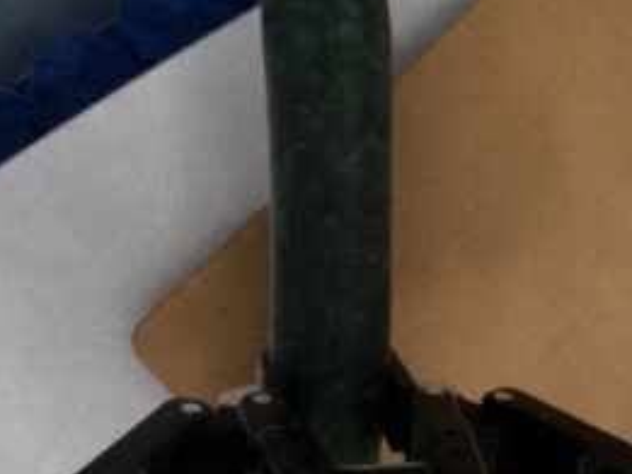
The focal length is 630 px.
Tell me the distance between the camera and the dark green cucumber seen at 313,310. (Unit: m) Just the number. 0.179
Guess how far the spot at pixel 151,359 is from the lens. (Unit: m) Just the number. 0.233
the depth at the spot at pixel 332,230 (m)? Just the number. 0.177
